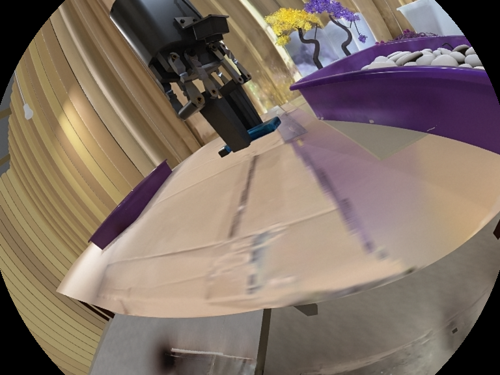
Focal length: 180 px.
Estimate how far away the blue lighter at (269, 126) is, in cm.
18.0
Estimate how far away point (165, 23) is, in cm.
10.2
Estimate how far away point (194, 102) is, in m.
0.129
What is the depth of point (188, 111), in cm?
13.8
